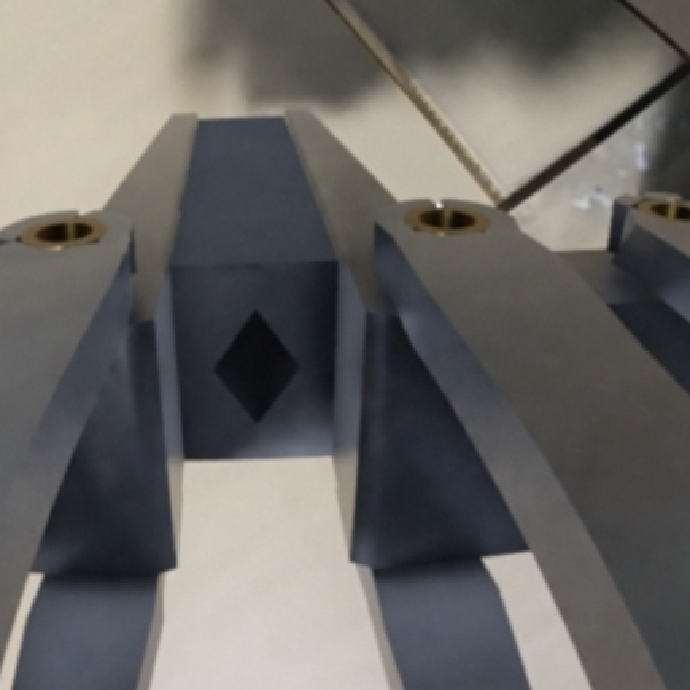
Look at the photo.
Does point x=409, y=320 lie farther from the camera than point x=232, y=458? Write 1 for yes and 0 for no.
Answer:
0
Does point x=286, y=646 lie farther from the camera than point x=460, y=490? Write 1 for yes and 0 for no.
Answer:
1
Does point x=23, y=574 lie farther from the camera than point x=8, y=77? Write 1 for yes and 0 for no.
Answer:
0
